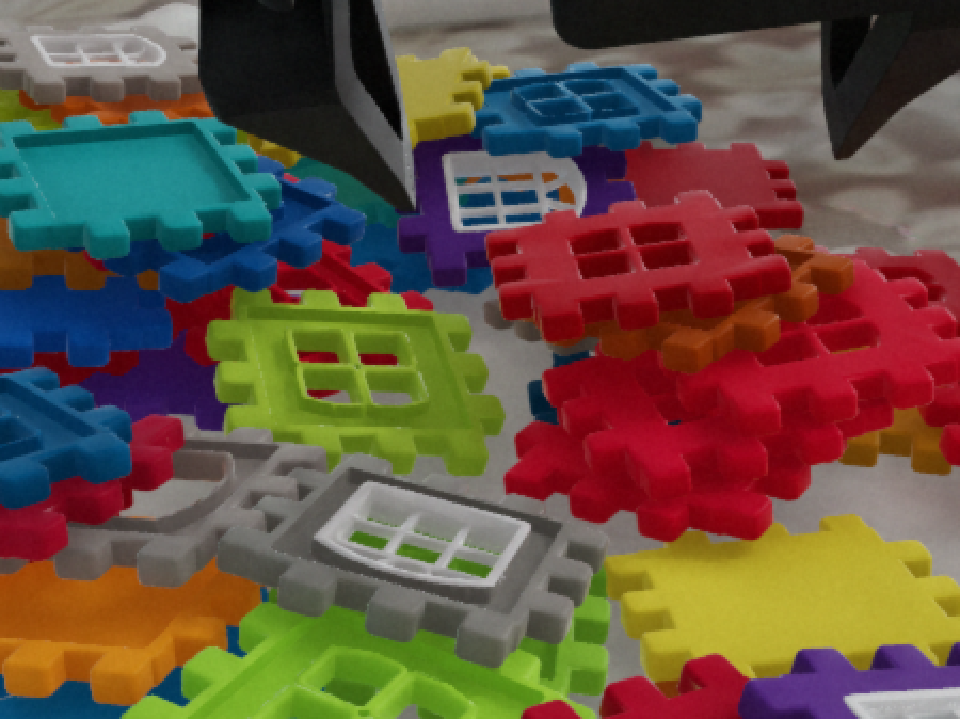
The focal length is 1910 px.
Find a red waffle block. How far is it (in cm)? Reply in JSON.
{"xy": [662, 250], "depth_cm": 38.1}
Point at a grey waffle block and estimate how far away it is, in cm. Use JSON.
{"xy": [542, 598], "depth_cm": 29.9}
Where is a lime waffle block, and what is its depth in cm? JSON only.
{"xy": [434, 393], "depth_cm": 38.1}
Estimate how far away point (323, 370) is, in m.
0.375
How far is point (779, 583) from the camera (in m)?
0.319
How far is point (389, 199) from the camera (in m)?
0.342
